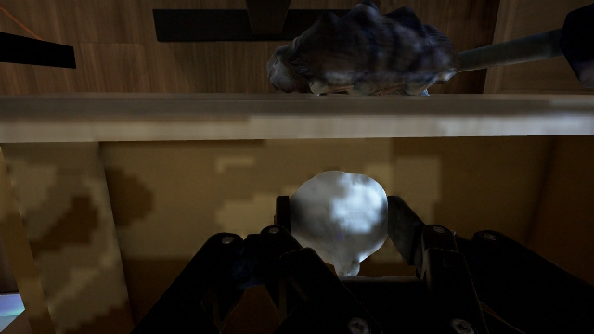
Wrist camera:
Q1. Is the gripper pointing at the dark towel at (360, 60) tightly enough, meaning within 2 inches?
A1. No

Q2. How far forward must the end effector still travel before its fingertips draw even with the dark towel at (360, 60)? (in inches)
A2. 1.4 inches

